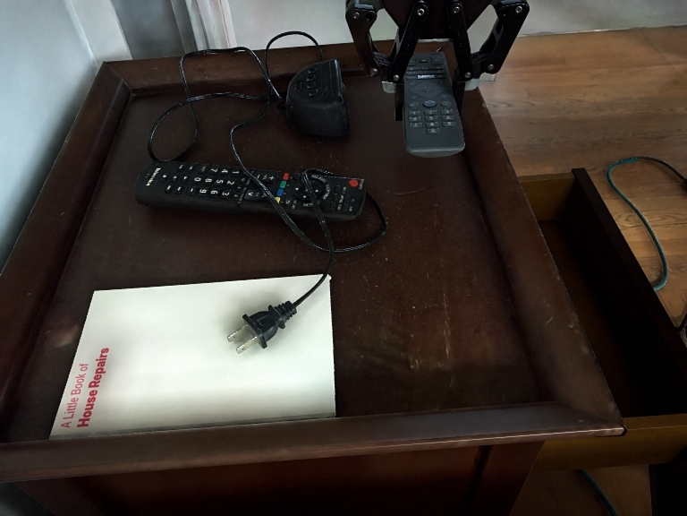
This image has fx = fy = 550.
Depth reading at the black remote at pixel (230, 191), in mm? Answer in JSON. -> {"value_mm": 487}
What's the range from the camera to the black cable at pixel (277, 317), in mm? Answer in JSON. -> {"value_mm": 393}
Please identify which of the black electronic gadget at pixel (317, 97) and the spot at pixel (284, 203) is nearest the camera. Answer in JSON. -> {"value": "spot at pixel (284, 203)"}
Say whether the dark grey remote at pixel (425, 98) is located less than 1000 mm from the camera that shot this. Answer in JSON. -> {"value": true}
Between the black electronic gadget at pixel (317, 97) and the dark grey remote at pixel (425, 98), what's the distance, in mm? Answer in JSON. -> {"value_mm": 134}
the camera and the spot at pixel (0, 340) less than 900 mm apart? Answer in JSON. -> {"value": true}
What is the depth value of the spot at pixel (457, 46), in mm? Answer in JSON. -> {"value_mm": 428}
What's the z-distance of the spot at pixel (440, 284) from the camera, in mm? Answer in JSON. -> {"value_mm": 438}
